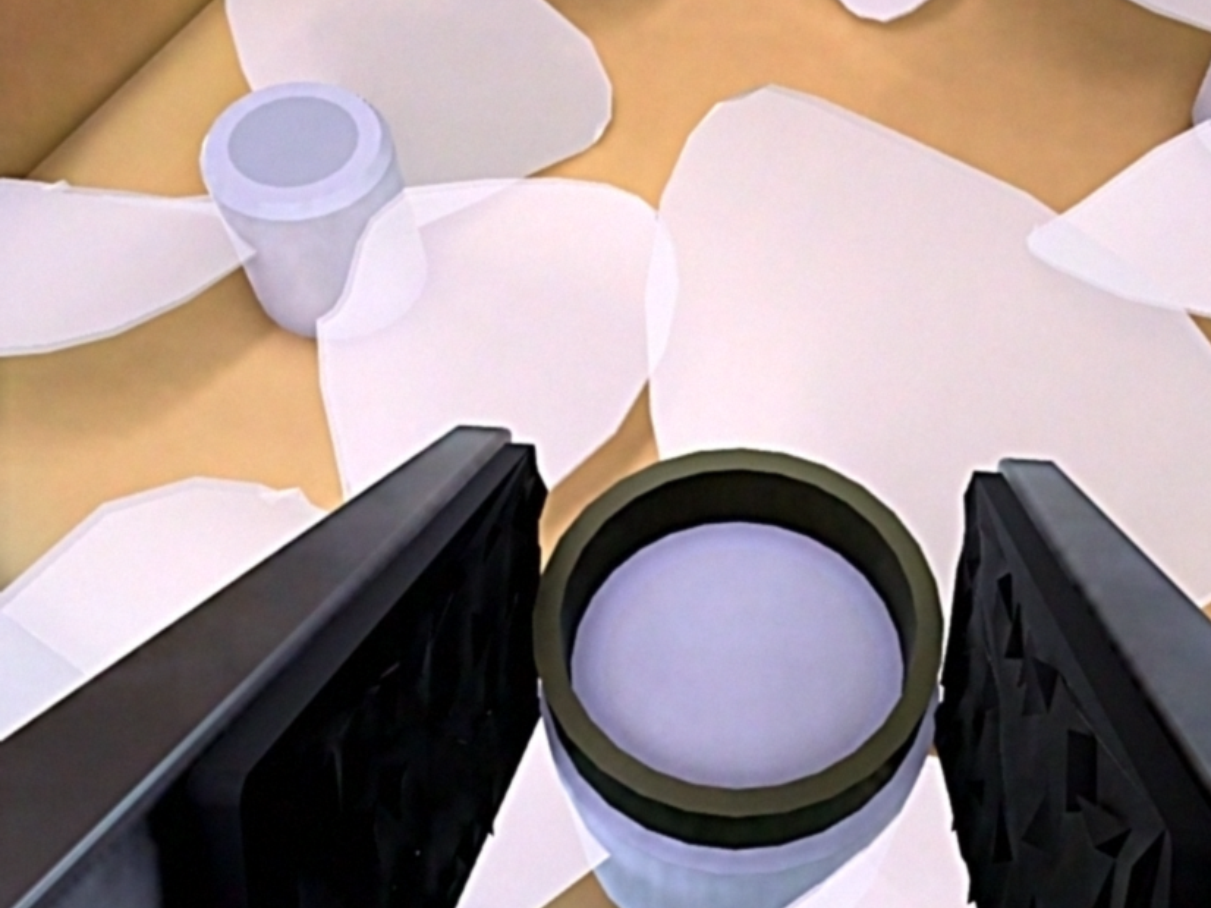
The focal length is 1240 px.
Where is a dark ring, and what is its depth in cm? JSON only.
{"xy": [730, 822], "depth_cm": 8.1}
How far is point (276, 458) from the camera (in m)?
0.206
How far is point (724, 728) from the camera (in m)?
0.090
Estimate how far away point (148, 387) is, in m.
0.212
